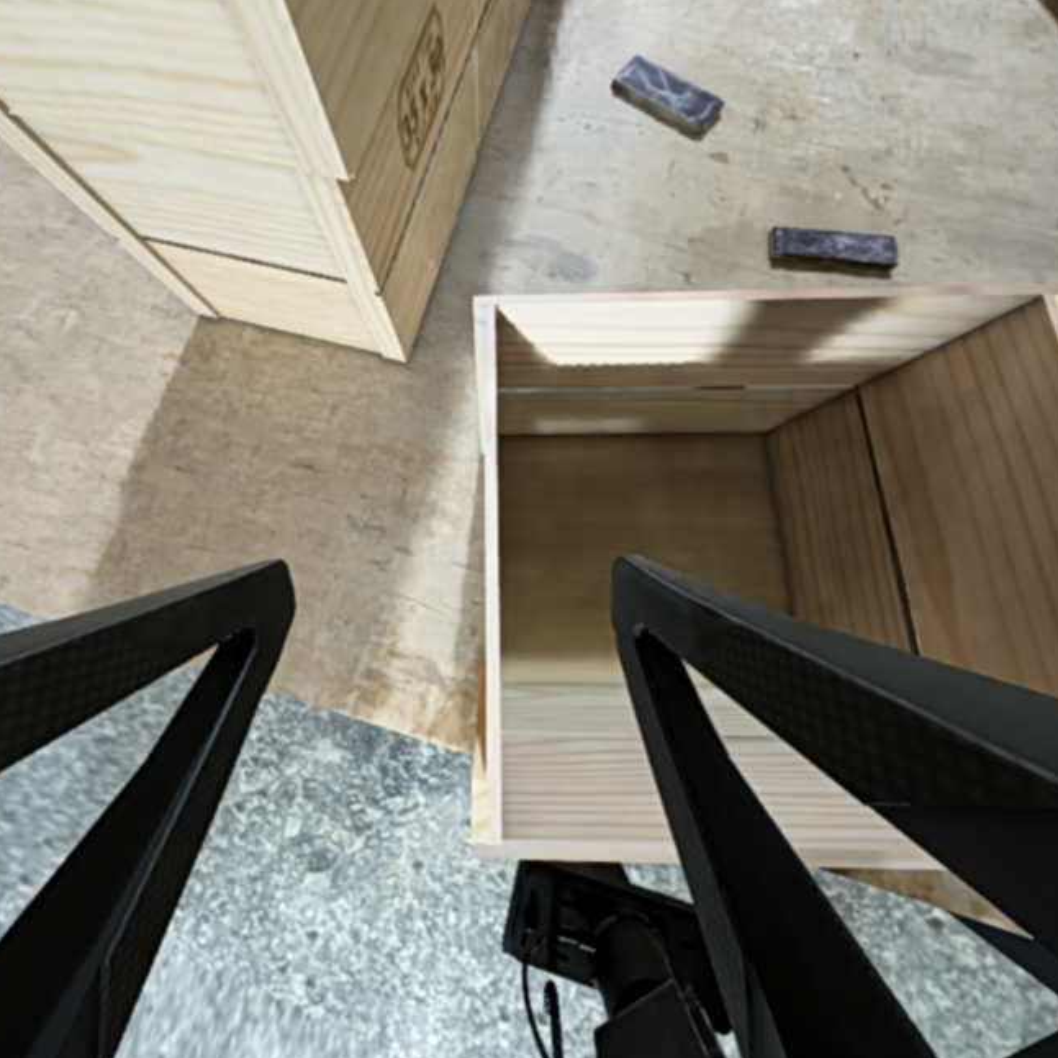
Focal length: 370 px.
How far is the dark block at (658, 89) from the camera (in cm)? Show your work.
Actual size ≈ 15.7 cm
Edge pixels: (622, 69), (712, 119)
Size in the image = sqrt((712 - 622)^2 + (119 - 69)^2) = 103 px
Distance = focal length * actual size / size in the image = 370 * 15.7 / 103 = 56.4 cm
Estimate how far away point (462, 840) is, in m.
1.05
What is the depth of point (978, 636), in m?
0.25
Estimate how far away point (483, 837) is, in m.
0.17
